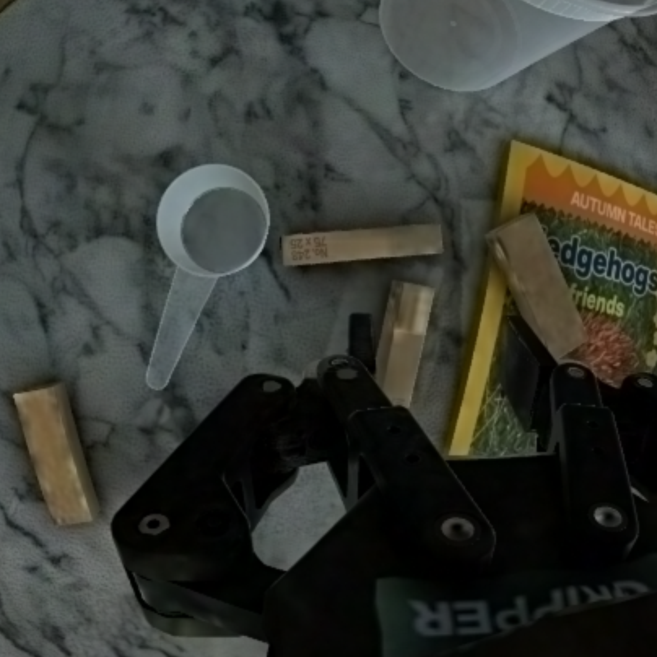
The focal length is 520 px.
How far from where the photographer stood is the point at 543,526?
0.079 metres

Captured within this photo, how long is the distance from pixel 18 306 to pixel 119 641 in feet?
0.697

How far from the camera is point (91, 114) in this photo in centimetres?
24.0

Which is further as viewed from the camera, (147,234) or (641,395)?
(147,234)

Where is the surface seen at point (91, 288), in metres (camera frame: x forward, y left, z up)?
(0.250, 0.121, 0.020)

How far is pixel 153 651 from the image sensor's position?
274mm

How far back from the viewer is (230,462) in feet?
0.313

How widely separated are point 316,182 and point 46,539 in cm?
25.3

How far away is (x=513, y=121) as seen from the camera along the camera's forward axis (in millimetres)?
264

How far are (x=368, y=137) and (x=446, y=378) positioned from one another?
0.435 ft

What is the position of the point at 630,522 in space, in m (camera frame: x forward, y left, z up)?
(0.070, -0.048, -0.031)

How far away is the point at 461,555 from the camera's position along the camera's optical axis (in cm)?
6.7

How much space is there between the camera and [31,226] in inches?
9.57

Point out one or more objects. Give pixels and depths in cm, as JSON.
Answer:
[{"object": "small translucent measuring cup", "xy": [192, 220], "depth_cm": 25.0}, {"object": "wooden block", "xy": [321, 252], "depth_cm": 23.5}]

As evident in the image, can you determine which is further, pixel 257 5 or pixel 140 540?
pixel 257 5

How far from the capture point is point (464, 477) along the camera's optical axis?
3.65 inches

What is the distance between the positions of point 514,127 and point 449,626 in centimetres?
26.7

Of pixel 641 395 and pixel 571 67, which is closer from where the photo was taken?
pixel 641 395
